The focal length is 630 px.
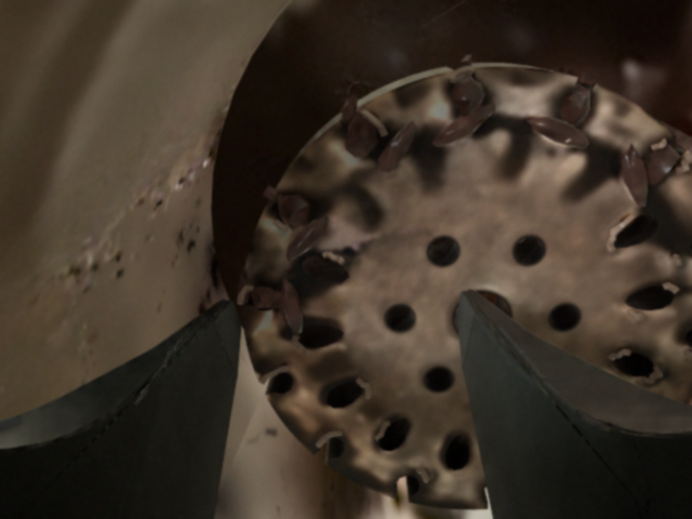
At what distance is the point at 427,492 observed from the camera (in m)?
0.17

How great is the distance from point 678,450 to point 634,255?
0.342 feet

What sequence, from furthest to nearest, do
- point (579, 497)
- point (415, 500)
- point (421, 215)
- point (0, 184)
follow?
point (415, 500)
point (421, 215)
point (0, 184)
point (579, 497)

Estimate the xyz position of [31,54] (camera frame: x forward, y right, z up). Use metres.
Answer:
(0.088, -0.044, 0.029)

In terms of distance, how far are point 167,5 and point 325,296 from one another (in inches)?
2.84

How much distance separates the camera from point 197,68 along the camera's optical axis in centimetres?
16.1

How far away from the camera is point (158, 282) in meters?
0.18

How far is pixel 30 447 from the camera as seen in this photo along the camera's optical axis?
66mm

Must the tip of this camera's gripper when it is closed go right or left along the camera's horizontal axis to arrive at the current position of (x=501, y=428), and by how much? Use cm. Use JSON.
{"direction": "right", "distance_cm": 2.8}

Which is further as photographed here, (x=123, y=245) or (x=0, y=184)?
(x=123, y=245)

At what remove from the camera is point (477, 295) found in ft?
0.46

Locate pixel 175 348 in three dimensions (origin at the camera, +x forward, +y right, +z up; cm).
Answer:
(11.2, -3.0, -1.6)

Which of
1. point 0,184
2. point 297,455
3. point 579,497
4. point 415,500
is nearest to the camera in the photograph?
point 579,497

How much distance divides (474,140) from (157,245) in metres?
0.10

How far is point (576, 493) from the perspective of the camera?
0.08 metres

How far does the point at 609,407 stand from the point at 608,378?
0.043 ft

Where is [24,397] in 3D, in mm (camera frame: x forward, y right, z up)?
(128, -66, -28)

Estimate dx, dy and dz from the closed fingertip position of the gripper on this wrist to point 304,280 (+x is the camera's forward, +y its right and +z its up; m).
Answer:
(0.005, -0.010, 0.002)

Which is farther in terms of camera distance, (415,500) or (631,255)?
(415,500)

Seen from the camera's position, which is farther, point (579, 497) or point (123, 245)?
point (123, 245)

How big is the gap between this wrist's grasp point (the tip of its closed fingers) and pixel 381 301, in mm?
11

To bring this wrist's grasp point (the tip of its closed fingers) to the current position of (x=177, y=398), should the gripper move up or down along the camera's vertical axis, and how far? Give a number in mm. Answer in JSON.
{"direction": "down", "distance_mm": 17}

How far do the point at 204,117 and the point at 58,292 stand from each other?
76mm

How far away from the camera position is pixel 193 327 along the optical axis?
0.12 metres

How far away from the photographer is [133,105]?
13.6cm

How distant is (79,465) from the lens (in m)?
0.07

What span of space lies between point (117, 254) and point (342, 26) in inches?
3.52
